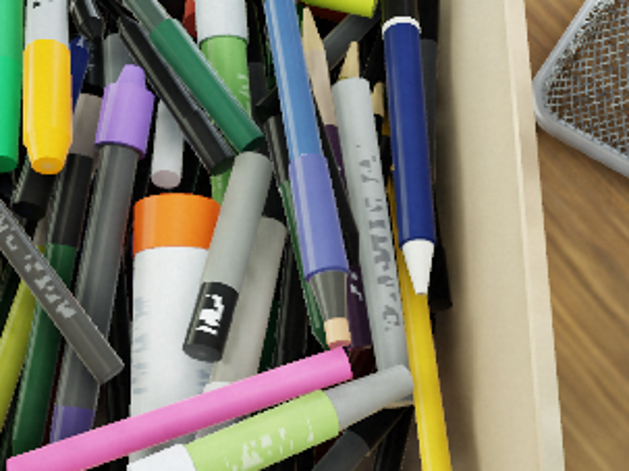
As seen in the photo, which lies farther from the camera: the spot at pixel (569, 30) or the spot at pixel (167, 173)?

The spot at pixel (569, 30)

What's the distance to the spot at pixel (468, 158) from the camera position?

25.3 centimetres

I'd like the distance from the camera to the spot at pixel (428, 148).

26.5 centimetres

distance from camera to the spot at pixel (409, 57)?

27.7 centimetres

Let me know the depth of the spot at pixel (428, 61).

28.7 centimetres

